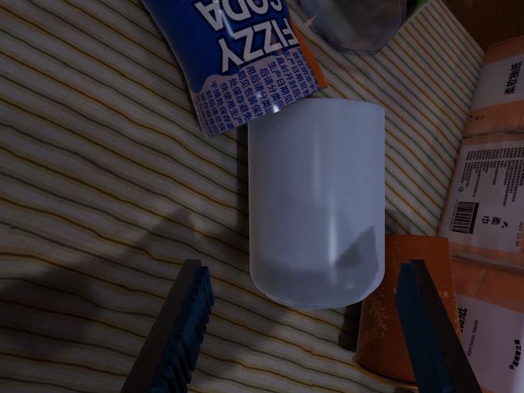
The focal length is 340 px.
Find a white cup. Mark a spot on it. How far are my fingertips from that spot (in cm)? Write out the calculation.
Where the fingertips would meet: at (304, 282), depth ≈ 13.5 cm
White cup: at (324, 262), depth ≈ 15.0 cm
Ahead = object depth - fingertip depth = 15.0 - 13.5 = 1.5 cm
Right of the fingertips ≈ 0.9 cm
Down from the fingertips ≈ -0.3 cm
Distance = √(ahead² + right² + down²) = √(1.5² + 0.9² + (-0.3)²) = 1.8 cm
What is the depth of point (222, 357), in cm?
19.3
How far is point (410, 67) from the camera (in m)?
0.29
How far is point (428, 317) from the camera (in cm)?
10.8
